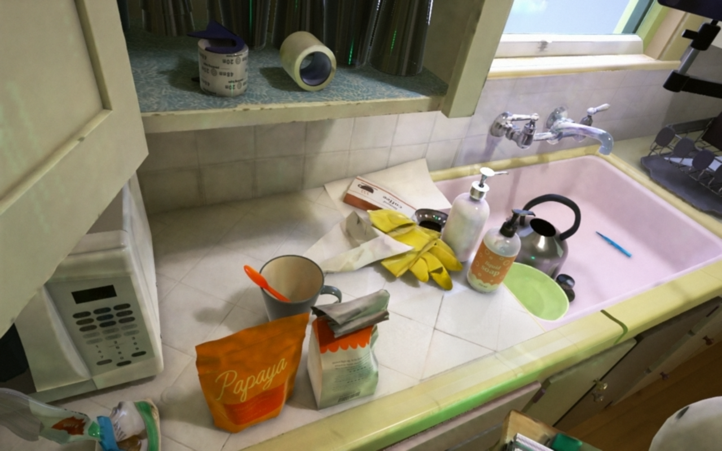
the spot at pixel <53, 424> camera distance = 426 millimeters
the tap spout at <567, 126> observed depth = 1064 millimeters
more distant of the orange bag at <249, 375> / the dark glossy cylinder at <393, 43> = the dark glossy cylinder
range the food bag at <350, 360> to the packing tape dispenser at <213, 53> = 400 millimeters
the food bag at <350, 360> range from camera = 553 millimeters
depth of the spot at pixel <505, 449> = 633 millimeters
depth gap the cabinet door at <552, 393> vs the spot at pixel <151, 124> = 499 millimeters
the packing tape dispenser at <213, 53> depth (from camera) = 459 millimeters
